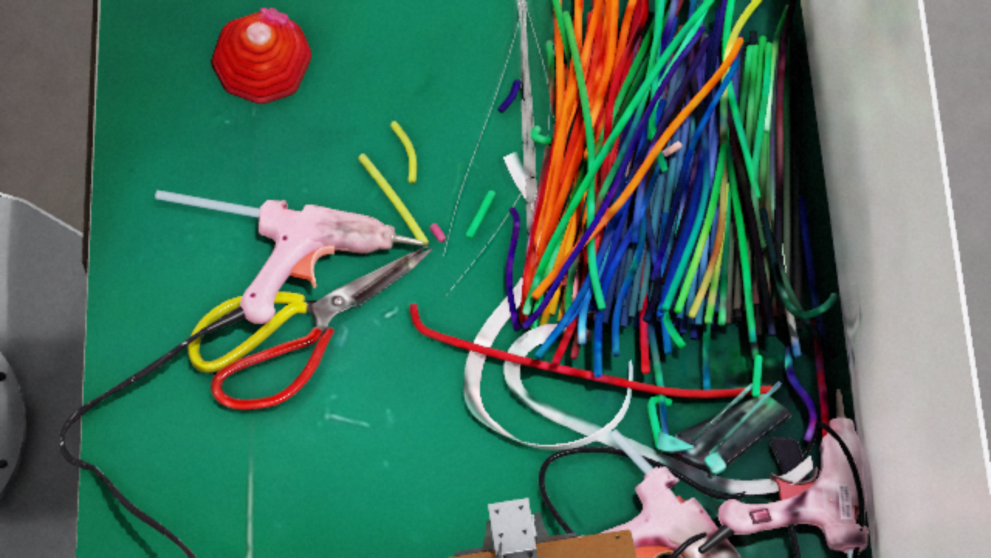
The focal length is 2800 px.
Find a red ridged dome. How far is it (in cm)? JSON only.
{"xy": [279, 45], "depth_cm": 225.5}
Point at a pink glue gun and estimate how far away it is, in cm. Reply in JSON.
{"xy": [810, 502], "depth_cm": 206.4}
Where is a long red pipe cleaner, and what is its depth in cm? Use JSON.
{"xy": [412, 310], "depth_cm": 217.0}
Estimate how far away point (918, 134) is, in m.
1.841
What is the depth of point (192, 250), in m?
2.210
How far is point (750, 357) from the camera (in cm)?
215.6
